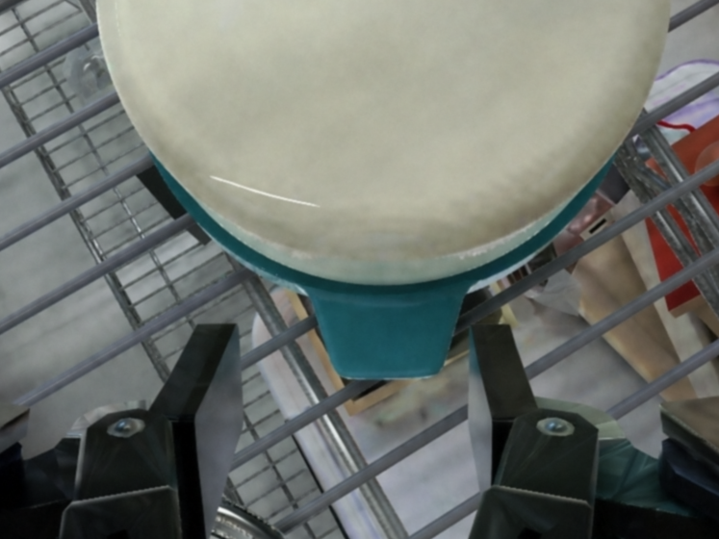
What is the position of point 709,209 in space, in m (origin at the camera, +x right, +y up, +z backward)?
(0.094, 0.016, -0.218)

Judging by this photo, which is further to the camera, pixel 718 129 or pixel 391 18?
pixel 718 129

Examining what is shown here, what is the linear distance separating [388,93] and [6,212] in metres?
0.902

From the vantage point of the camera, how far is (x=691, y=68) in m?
0.657

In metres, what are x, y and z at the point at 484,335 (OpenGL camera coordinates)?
(0.022, -0.012, -0.146)

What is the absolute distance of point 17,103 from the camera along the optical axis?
0.872 meters

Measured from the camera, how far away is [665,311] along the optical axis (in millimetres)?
502

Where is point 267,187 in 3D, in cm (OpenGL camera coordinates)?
(-1.7, 1.6, -15.6)

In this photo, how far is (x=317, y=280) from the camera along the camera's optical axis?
0.639 ft

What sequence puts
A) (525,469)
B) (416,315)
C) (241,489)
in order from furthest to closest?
(241,489), (416,315), (525,469)

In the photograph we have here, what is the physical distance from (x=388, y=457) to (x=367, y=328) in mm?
36

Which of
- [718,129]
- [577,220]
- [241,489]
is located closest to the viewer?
[718,129]

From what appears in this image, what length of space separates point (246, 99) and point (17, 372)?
86.2cm

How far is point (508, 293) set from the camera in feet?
0.697

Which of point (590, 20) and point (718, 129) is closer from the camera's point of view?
point (590, 20)

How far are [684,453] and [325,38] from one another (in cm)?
10.1

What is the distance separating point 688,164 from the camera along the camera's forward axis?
0.444 metres

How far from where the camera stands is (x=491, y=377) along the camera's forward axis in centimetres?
13.0

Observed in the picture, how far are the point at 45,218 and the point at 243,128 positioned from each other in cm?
8.7

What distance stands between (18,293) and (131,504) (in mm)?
929

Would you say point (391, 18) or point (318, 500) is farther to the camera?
point (318, 500)

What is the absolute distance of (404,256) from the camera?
6.27 inches

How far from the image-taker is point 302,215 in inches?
6.14
